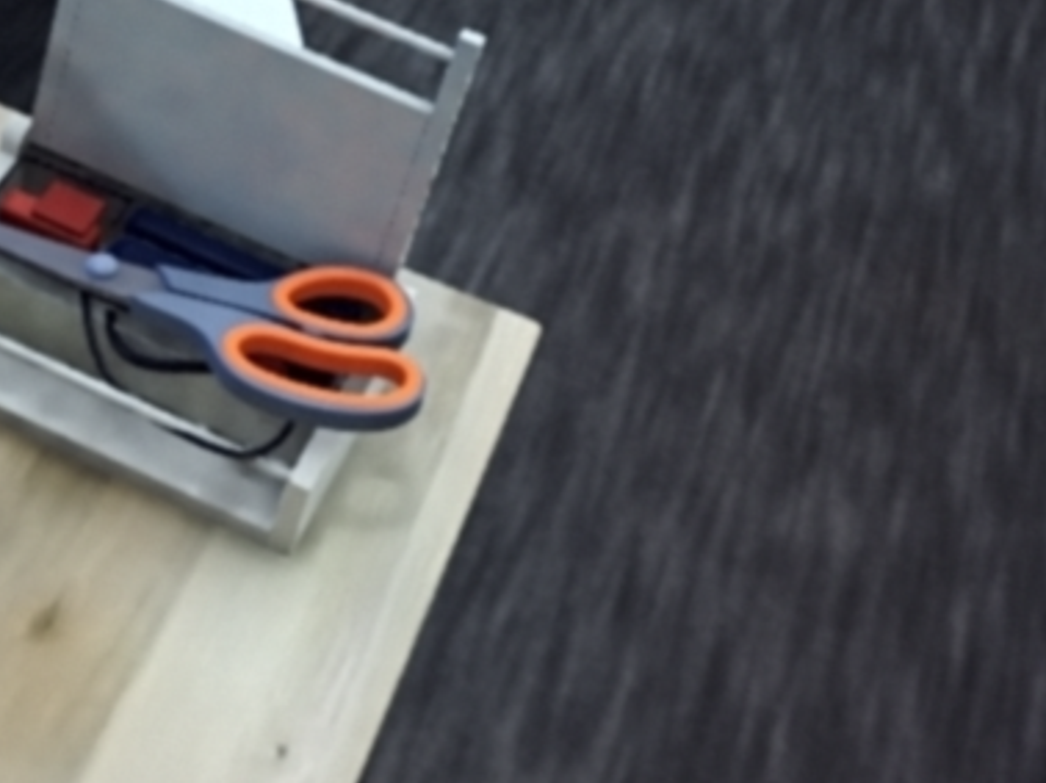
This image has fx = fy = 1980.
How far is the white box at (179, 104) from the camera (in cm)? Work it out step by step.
Real size ~ 16.2 cm
Edges: (47, 50), (422, 206)
Size in the image = sqrt((422 - 47)**2 + (206 - 50)**2) = 406 px
Distance = focal length * real size / size in the image = 1980 * 16.2 / 406 = 79.0 cm
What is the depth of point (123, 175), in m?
0.802
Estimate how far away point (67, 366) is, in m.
0.785
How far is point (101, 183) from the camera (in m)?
0.811
